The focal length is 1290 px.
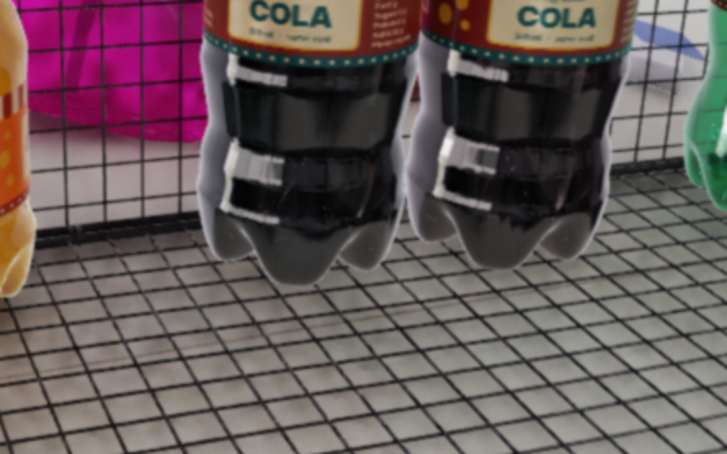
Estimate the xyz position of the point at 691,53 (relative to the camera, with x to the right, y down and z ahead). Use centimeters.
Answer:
(14.7, -7.8, 60.0)

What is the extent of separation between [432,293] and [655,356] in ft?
0.216

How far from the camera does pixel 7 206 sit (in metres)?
0.325

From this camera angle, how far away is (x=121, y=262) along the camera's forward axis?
14.94 inches

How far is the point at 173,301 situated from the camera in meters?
0.369

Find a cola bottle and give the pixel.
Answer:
(528, 61)

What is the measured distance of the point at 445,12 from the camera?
14.58 inches

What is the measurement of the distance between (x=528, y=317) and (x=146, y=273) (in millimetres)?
113

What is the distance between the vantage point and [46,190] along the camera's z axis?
1.428ft

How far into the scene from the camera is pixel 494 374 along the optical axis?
13.42 inches

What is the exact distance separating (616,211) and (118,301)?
7.19 inches

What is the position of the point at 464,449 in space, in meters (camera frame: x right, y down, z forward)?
(0.024, 0.053, 0.313)

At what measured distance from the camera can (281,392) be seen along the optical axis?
12.97 inches

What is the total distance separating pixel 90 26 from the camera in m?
0.483

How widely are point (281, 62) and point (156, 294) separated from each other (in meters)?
0.080
